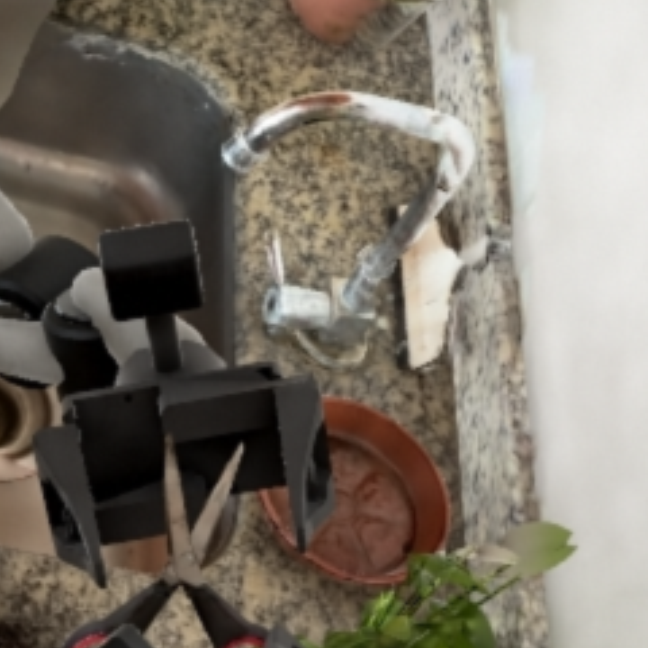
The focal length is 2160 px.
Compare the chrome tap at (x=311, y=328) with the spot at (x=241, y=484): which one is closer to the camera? The spot at (x=241, y=484)
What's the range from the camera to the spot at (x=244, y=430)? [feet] ~3.2 feet
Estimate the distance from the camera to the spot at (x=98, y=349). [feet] ~3.5 feet
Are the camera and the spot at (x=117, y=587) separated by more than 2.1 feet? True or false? True
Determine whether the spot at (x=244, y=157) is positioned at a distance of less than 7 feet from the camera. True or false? True
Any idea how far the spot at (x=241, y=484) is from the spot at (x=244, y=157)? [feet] ~1.3 feet
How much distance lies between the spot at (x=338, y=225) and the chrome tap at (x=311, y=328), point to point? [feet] ~0.4 feet
